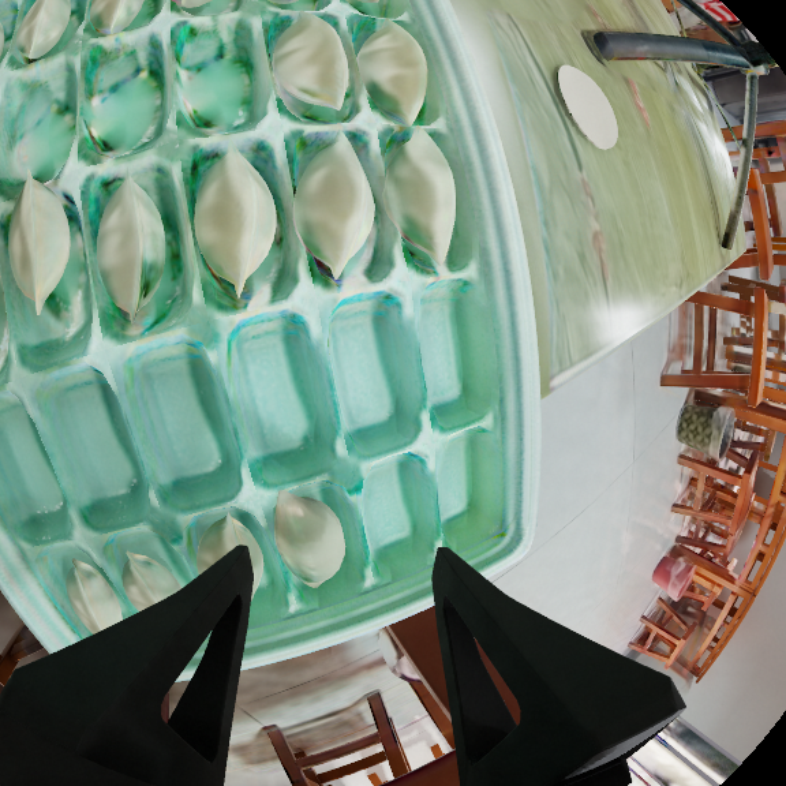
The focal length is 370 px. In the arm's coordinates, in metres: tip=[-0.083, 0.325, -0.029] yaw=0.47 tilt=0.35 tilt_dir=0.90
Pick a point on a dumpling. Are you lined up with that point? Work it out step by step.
Dumpling: at (299, 55)
Spot straight below the gripper: (318, 517)
Gap right in the picture ≈ -0.008 m
Gap up in the picture ≈ 0.167 m
Picture right, in the arm's axes = (cos(yaw), sin(yaw)) = (cos(0.47), sin(0.47)) = (0.892, 0.453)
Picture up, in the arm's axes = (-sin(yaw), cos(yaw)) = (-0.453, 0.892)
Move = gap right × picture right + gap up × picture up = -0.008 × (0.892, 0.453) + 0.167 × (-0.453, 0.892) = (-0.083, 0.145) m
Goal = tip + move = (-0.083, 0.325) + (-0.083, 0.145) = (-0.166, 0.470) m
Length of the move = √((-0.083)² + 0.145²) = 0.167 m
Lined up (within 0.02 m)? 0.167 ≥ 0.02, so no
